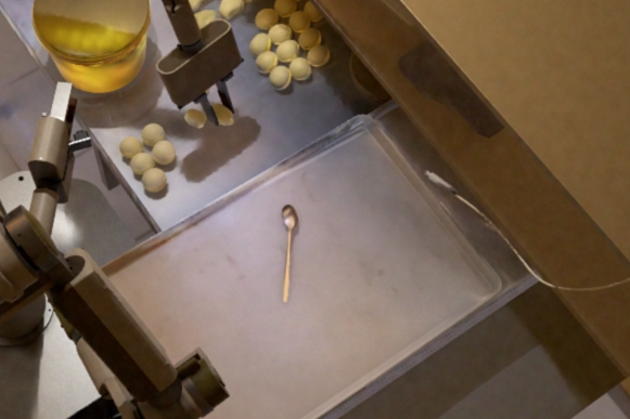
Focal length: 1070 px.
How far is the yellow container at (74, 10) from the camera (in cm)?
195.4
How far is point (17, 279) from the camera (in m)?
1.26
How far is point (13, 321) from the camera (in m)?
2.28
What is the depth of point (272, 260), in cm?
182.5
